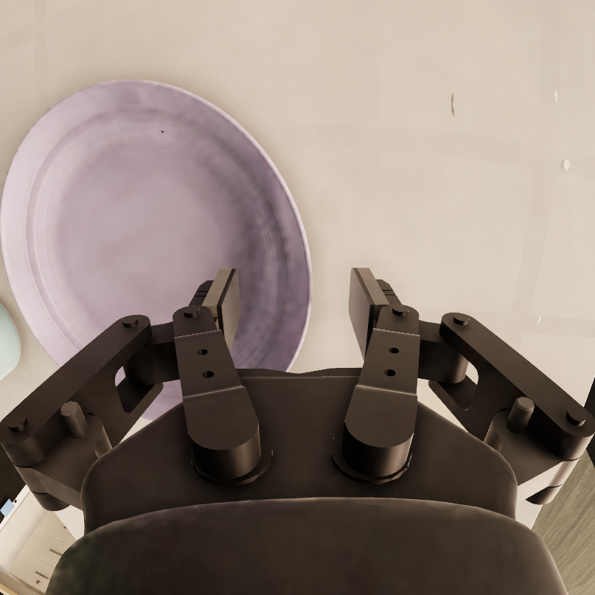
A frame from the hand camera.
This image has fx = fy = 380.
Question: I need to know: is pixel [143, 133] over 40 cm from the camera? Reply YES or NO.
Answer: NO.

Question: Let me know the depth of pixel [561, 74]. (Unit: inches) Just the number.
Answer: 5.0

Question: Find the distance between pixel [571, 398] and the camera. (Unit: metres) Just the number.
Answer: 0.073

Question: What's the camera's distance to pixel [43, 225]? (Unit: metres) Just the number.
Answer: 0.196

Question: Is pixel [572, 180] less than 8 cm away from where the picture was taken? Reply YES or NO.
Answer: NO.

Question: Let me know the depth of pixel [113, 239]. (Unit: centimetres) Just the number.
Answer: 19.9

